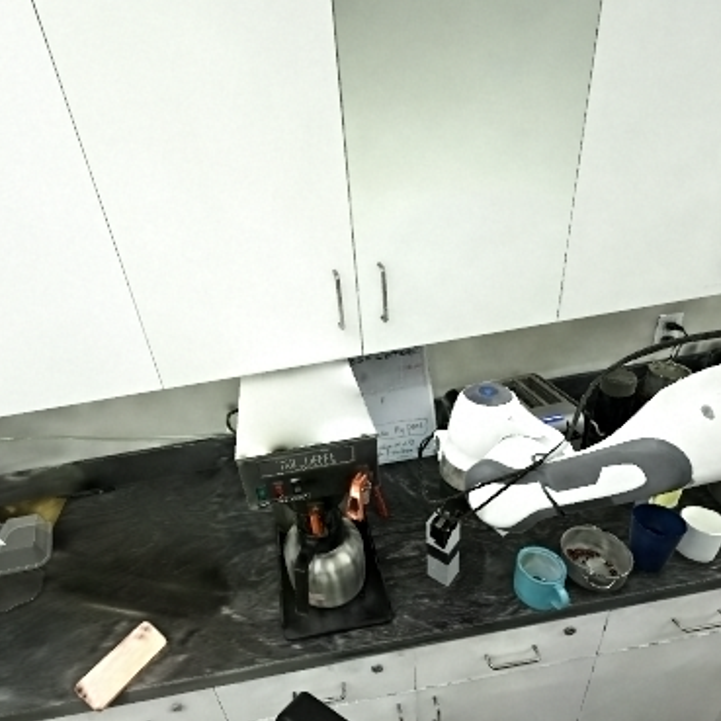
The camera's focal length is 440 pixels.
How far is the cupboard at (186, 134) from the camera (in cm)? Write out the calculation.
Real span ≈ 39.4 cm
Opposite edges: (82, 143), (341, 121)
Span in pixels = √((341 - 82)² + (143 - 121)²) = 260 px
Depth = focal length · real span / span in pixels = 440 · 39.4 / 260 = 66.7 cm
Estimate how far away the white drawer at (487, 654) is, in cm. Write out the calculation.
Real span ≈ 39.5 cm
Opposite edges: (414, 669), (601, 632)
Span in pixels = √((601 - 414)² + (669 - 632)²) = 191 px
Depth = focal length · real span / span in pixels = 440 · 39.5 / 191 = 91.0 cm
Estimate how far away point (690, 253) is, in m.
0.84
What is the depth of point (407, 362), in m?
1.21
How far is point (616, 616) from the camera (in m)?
0.88
